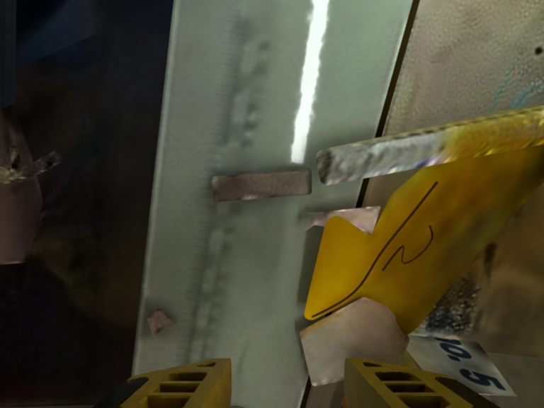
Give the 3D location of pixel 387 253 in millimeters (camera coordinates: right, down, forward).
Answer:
(63, 27, 257)

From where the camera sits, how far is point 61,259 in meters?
0.739

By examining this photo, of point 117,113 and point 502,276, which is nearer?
point 502,276

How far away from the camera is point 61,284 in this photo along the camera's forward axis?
29.65 inches

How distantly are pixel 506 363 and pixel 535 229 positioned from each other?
3.41 inches

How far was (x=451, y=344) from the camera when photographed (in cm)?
30.3

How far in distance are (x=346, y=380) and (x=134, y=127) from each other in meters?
0.594

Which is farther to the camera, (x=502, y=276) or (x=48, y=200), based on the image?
(x=48, y=200)

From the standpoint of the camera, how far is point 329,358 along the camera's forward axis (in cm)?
28.5

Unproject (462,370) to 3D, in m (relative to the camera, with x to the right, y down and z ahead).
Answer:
(0.112, 0.098, 0.280)

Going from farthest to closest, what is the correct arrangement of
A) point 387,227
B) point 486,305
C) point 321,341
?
point 486,305, point 321,341, point 387,227

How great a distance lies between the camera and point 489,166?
8.84 inches

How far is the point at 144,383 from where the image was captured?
0.422 ft

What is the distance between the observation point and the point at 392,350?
281 mm

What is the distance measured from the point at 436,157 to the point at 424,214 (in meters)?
0.036

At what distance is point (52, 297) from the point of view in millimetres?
759

